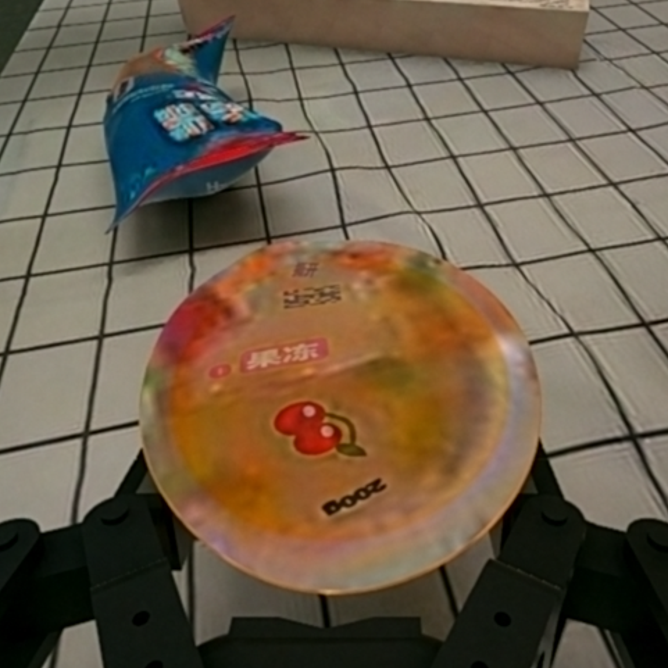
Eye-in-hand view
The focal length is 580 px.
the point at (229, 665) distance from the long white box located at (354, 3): 0.428 m
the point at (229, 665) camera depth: 0.093 m
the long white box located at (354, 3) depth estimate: 0.407 m
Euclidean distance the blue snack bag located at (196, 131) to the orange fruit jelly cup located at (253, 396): 0.186 m
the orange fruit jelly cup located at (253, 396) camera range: 0.130 m
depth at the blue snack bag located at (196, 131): 0.273 m
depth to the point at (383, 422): 0.123 m
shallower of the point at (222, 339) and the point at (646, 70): The point at (222, 339)
